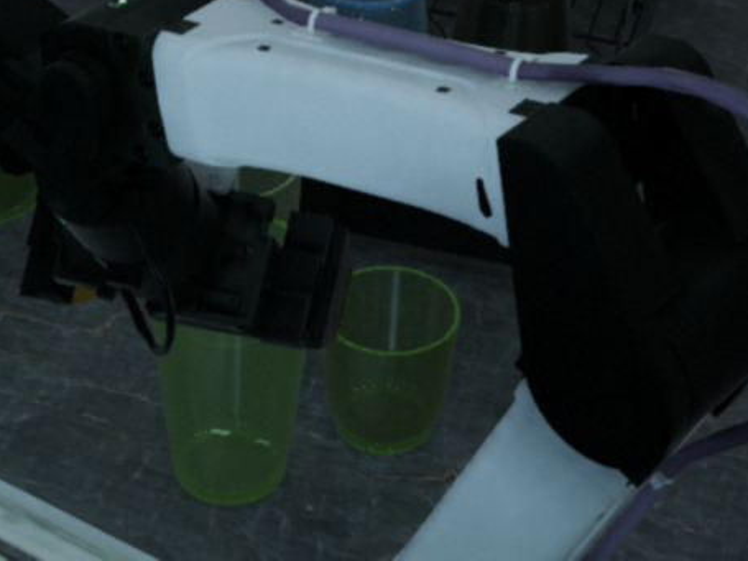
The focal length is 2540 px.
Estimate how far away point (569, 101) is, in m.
0.875
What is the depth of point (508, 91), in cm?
88.2
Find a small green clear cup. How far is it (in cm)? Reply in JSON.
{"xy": [398, 380], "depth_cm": 132.1}
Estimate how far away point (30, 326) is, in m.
1.438
